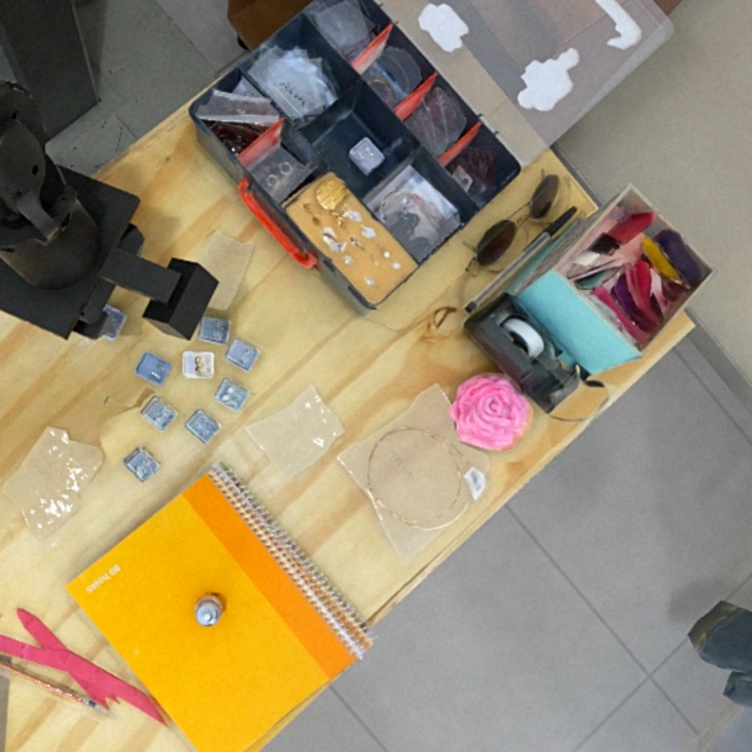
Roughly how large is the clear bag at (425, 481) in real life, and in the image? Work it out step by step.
Physical span ≈ 10.2 cm
Edge pixels: (386, 424), (454, 522)
Apparent span = √((454 − 386)² + (522 − 424)²) = 119 px
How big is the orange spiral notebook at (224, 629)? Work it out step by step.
Physical span ≈ 19.1 cm
Edge pixels: (141, 525), (291, 712)
Apparent span = √((291 − 141)² + (712 − 525)²) = 240 px
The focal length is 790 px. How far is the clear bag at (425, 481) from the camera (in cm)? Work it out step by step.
Distance = focal length × physical span ÷ apparent span = 790 × 10.2 ÷ 119 = 67.7 cm
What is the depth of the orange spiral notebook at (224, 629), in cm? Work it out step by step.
Distance = focal length × physical span ÷ apparent span = 790 × 19.1 ÷ 240 = 62.9 cm
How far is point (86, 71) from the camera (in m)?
1.253
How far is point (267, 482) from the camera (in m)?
0.669
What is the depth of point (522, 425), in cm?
68.7
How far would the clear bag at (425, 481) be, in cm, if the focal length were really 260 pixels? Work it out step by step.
Distance = focal length × physical span ÷ apparent span = 260 × 10.2 ÷ 119 = 22.3 cm
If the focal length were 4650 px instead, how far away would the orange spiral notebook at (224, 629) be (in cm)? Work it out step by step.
Distance = focal length × physical span ÷ apparent span = 4650 × 19.1 ÷ 240 = 370.1 cm
